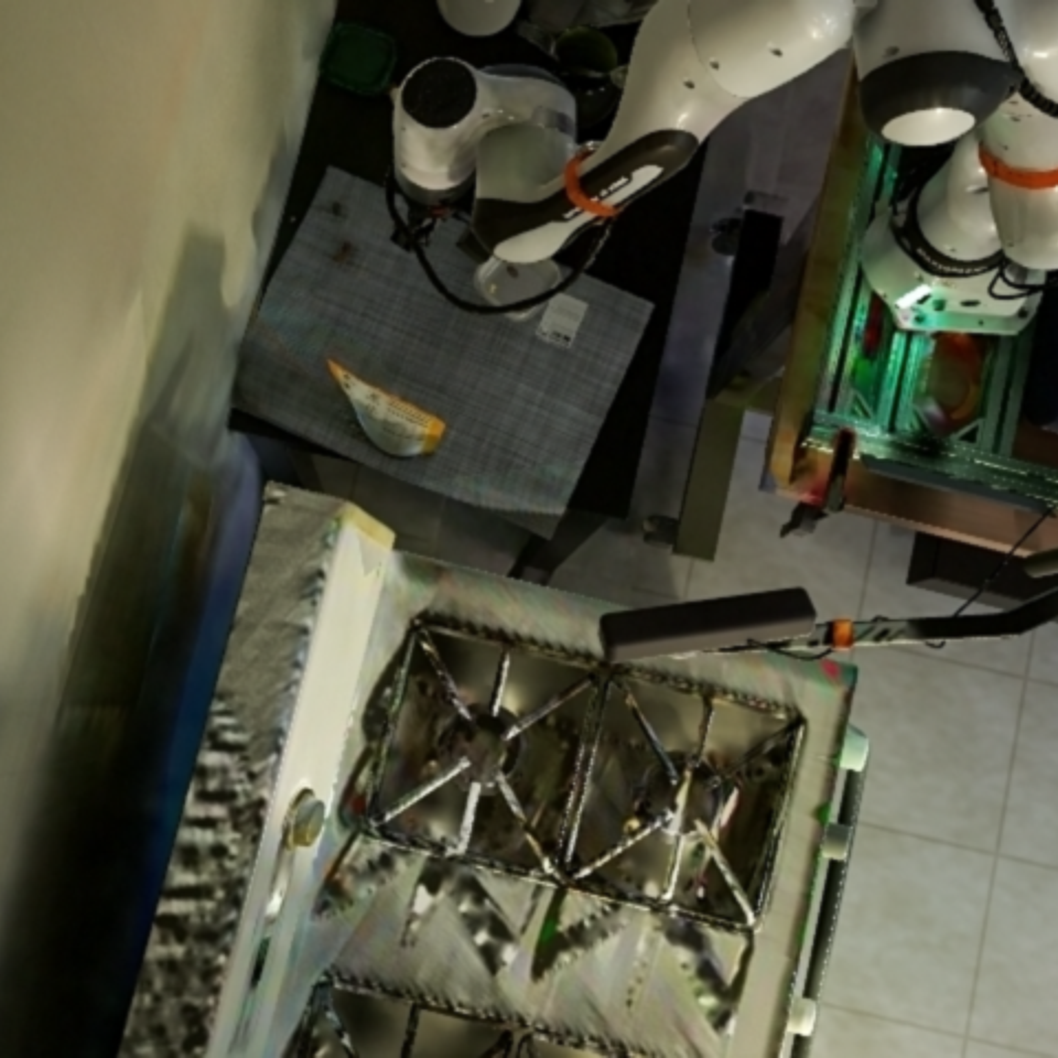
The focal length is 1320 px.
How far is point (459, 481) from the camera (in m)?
1.607
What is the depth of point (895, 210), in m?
1.532
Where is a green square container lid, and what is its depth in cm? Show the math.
Location: (360, 45)
Edges: (324, 44), (394, 72)
Size in pixels = √((394 − 324)² + (72 − 44)²) = 75 px
Actual size ≈ 9.7 cm
Distance = focal length × actual size / size in pixels = 1320 × 9.7 / 75 = 170.7 cm
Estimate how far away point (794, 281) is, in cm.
178.9
